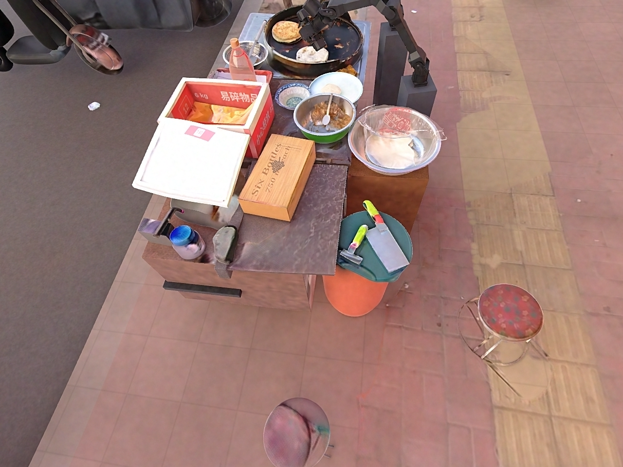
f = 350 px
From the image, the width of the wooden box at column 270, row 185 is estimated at 0.21 m.
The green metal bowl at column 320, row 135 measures 0.26 m across.
